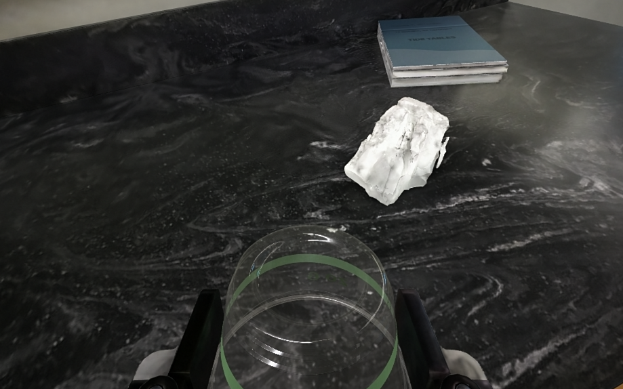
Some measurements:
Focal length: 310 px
Estimate how far from the lens the book near [403, 74] is. (in cm) No need to be exact. Tell me briefly. Answer: Roughly 43 cm from the viewpoint.
Checking: how far is the book near [403, 74] from the surface at [157, 53] (cm)? No need to be exact. Tell me briefly. Answer: Straight line: 40 cm.
I want to know how far the surface at [157, 53] is from the camera. (in cm) No need to be exact. Tell me briefly. Answer: About 51 cm.
